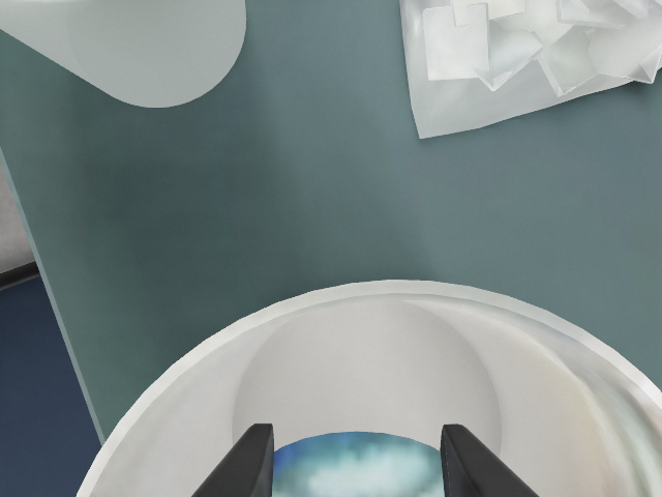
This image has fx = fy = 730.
**Which is the more distant of pixel (x=51, y=409) and pixel (x=614, y=141)? Tell me briefly.**
Probably pixel (x=51, y=409).

**What's the camera's distance to pixel (x=381, y=422)? Round it. Tell me briefly.**
Roughly 0.20 m.

**Measure how far pixel (x=614, y=141) and pixel (x=381, y=422) are from each other. Round it. Answer in a sentence.**
I get 0.11 m.

**At what distance from the camera does pixel (x=56, y=149) appear? Round it. Answer in a sentence.**
The depth is 0.21 m.

